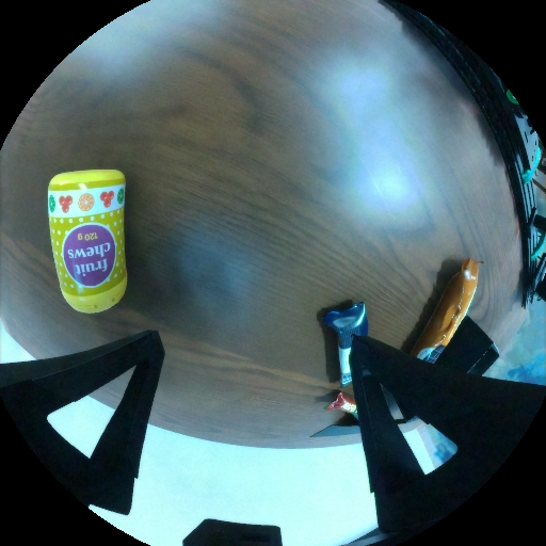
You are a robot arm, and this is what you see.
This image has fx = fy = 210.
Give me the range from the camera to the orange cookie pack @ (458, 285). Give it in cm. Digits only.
16.1
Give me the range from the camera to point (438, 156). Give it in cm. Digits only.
12.0
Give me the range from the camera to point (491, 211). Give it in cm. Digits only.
14.8
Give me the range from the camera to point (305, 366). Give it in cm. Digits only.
22.2
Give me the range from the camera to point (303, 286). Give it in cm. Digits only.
16.9
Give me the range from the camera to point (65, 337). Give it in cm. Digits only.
17.8
